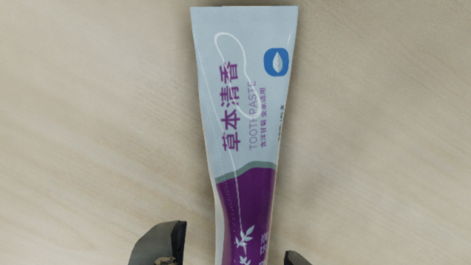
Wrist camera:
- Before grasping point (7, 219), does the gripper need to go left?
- Yes
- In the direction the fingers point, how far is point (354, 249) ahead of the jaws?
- ~1.7cm
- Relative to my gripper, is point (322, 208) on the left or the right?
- Right
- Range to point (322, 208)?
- ~21.1cm
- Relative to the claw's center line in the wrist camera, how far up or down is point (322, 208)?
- 2.5cm up
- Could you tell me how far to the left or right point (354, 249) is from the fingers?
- 6.9cm to the right
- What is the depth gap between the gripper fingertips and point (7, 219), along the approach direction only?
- ~1.1cm
